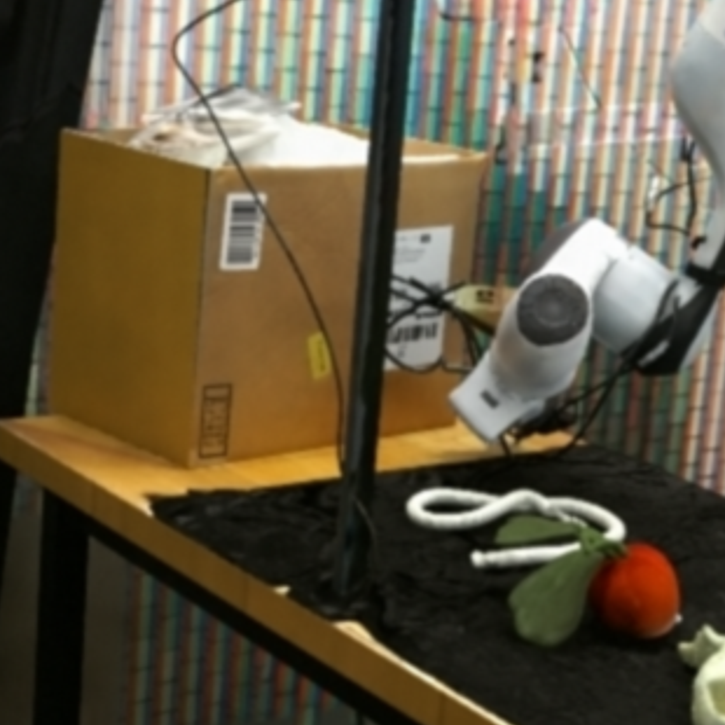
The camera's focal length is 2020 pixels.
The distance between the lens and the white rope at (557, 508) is 1.97 meters.
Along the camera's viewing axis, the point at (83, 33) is 2.35 meters out.
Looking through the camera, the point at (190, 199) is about 2.00 meters away.
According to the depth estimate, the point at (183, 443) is 2.05 meters from the camera.
